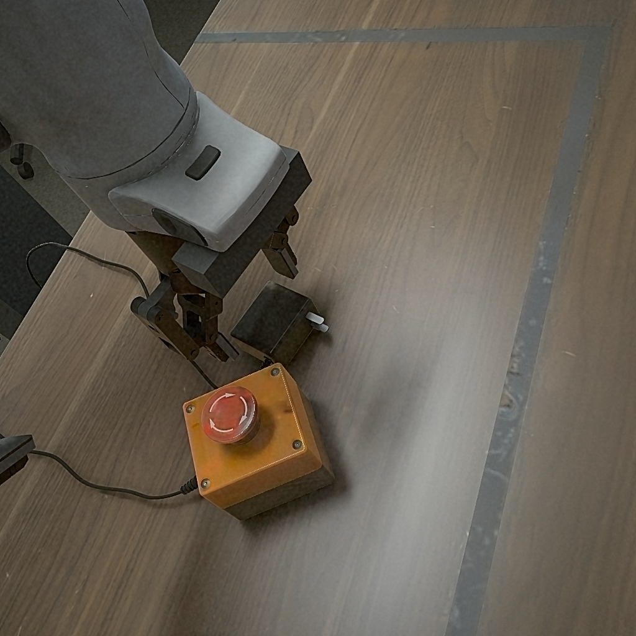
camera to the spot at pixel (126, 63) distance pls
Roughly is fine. 12 inches
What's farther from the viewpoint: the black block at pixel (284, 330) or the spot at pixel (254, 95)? the spot at pixel (254, 95)
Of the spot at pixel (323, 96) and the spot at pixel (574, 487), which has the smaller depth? the spot at pixel (574, 487)
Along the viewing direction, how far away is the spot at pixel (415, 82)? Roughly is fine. 26 inches
